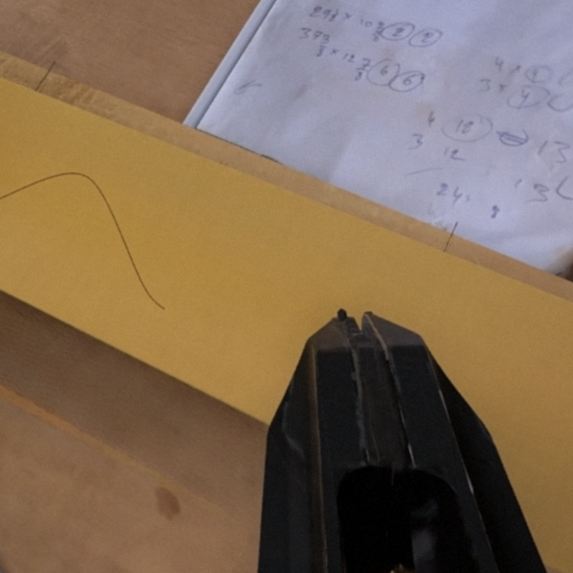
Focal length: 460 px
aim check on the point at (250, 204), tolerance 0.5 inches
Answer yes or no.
No

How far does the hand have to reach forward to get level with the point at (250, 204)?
Approximately 2.0 inches

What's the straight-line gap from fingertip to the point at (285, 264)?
Approximately 1.5 inches

